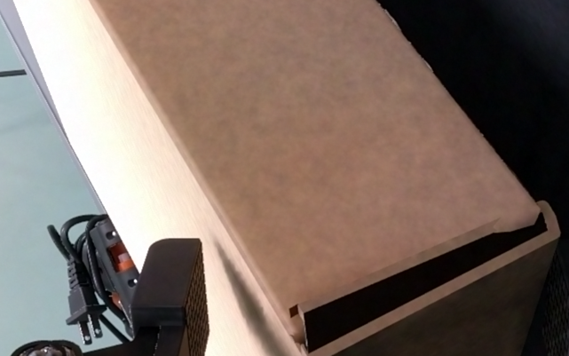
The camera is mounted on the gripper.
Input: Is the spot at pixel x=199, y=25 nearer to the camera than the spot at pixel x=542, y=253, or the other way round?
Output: The spot at pixel x=542, y=253.
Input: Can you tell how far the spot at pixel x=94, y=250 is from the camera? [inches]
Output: 25.9 inches.
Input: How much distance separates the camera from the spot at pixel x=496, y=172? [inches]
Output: 5.7 inches.
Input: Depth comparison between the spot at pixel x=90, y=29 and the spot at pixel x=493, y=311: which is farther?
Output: The spot at pixel x=90, y=29.
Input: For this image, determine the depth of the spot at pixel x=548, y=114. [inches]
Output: 6.6 inches.
